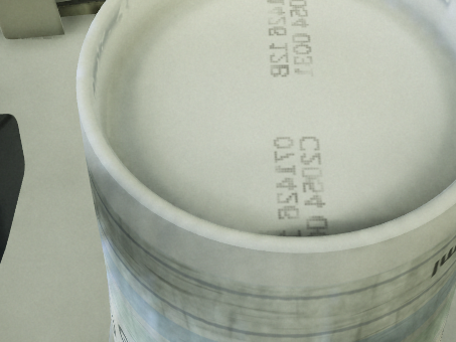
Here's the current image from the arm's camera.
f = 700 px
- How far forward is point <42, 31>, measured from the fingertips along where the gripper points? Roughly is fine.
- 16 centimetres
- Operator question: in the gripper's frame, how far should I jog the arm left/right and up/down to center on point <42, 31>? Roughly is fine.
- 9 centimetres left, 4 centimetres down
